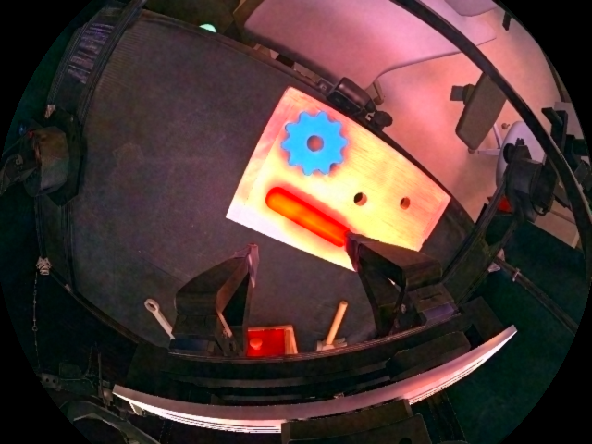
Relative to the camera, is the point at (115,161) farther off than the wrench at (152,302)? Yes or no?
no
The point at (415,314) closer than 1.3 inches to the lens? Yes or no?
no
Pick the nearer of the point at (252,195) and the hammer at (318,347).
the point at (252,195)
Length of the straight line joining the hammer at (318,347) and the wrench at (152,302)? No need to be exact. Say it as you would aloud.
sixteen inches
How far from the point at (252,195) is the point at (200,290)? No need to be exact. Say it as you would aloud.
four inches
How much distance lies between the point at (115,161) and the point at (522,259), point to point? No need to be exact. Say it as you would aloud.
thirty-eight inches
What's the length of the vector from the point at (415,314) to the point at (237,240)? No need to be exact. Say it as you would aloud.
twelve inches
